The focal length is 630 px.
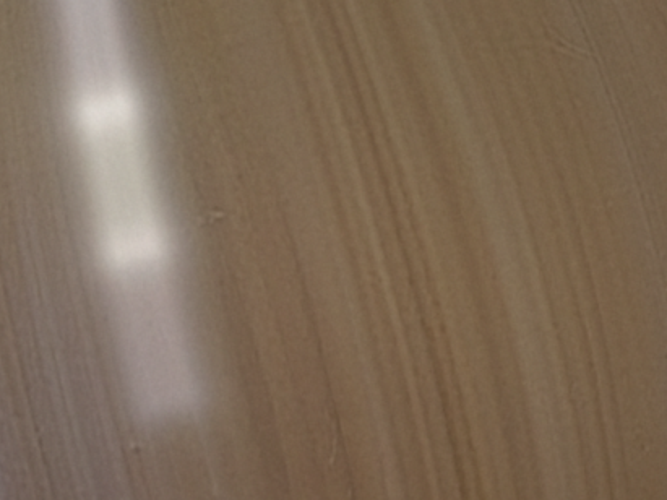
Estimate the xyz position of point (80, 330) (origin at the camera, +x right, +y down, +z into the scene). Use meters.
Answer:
(-0.065, 0.020, 0.152)

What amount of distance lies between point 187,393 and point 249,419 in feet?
0.056

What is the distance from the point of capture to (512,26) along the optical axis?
0.183 metres

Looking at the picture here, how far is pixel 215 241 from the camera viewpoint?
0.161 metres

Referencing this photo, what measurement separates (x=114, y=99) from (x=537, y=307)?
0.130 metres

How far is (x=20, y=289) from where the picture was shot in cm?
15.2

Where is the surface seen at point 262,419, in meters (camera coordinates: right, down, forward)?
(-0.018, 0.043, 0.155)

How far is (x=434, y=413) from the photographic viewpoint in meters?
0.162

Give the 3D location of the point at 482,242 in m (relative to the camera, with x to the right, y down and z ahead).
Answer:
(0.041, -0.003, 0.171)

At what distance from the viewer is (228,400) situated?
0.155m

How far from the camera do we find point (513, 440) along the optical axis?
0.538ft

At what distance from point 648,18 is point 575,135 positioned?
0.061 m

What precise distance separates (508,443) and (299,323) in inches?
2.63

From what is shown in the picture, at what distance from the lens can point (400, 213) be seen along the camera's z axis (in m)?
0.169

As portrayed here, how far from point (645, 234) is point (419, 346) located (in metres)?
0.082

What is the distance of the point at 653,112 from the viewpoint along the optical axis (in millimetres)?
187

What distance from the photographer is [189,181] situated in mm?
162
